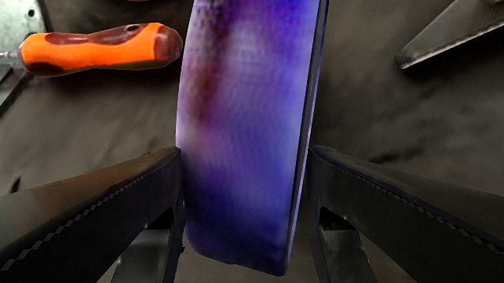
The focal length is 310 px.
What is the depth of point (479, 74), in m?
0.172
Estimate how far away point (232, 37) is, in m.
0.063
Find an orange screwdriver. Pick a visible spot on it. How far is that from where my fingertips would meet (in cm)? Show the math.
Where the fingertips would meet: pixel (244, 173), depth ≈ 7.0 cm
Orange screwdriver: pixel (115, 53), depth ≈ 18.9 cm
Forward = object depth − fingertip depth = 18.9 − 7.0 = 11.9 cm
Right of the fingertips ≈ -7.4 cm
Down from the fingertips ≈ -4.4 cm
Straight-line distance = √(forward² + right² + down²) = √(11.9² + (-7.4)² + (-4.4)²) = 14.7 cm
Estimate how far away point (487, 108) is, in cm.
17.0
